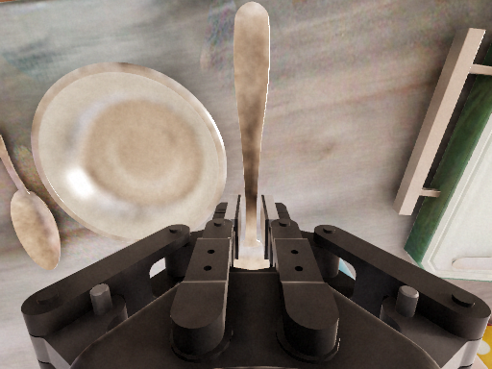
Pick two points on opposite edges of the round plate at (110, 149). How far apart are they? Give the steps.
Real span ≈ 14.3 cm
Edge pixels: (36, 168), (218, 132)
Span in the image = √((218 − 36)² + (168 − 132)²) = 186 px
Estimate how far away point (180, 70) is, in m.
0.208
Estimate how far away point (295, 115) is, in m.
0.225
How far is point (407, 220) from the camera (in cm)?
26.9
